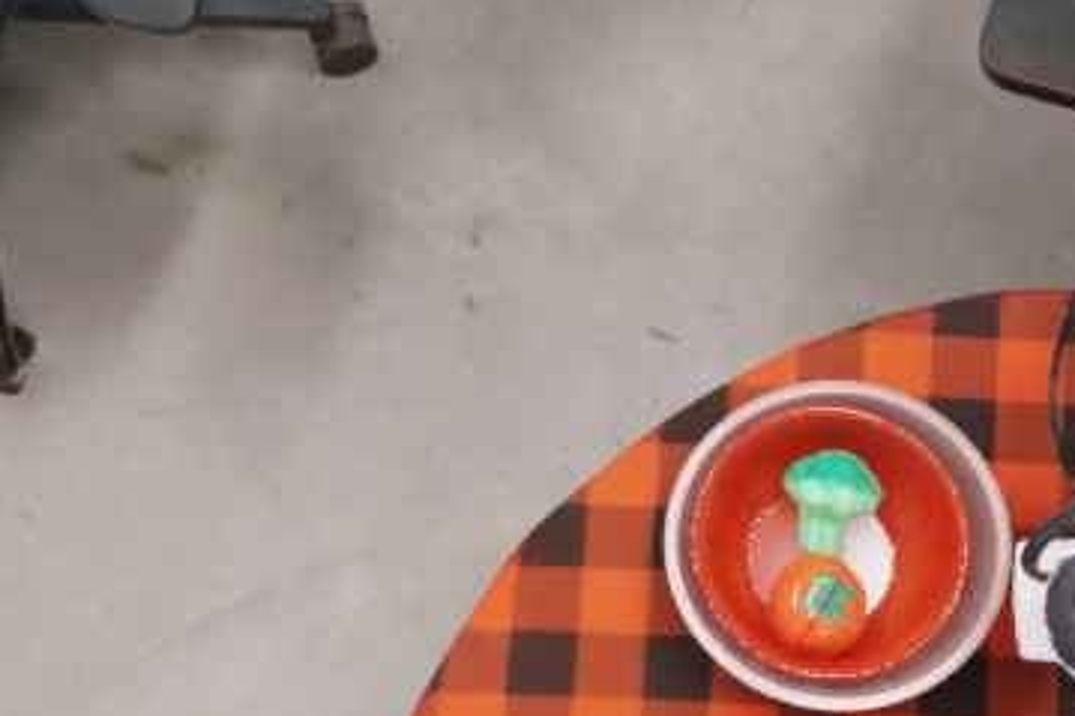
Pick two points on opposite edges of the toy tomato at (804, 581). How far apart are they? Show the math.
Actual size ≈ 5.4 cm
Edges: (775, 633), (821, 554)
Size in the image = √((821 − 775)² + (633 − 554)²) = 91 px
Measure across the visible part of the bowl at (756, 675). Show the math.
Actual size ≈ 20.0 cm
Edges: (664, 545), (1011, 545)
Size in the image = 1011 − 664 = 347 px
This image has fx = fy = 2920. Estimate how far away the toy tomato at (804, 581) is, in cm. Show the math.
Depth = focal length × actual size / size in the image = 2920 × 5.4 / 91 = 173.3 cm
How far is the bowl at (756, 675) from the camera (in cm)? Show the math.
Depth = focal length × actual size / size in the image = 2920 × 20.0 / 347 = 168.3 cm
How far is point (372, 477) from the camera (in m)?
2.60
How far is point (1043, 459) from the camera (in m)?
1.79
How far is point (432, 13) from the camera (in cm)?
277.2
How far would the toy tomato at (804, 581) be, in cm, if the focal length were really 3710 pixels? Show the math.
Depth = focal length × actual size / size in the image = 3710 × 5.4 / 91 = 220.2 cm
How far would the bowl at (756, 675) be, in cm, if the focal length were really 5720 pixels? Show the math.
Depth = focal length × actual size / size in the image = 5720 × 20.0 / 347 = 329.7 cm
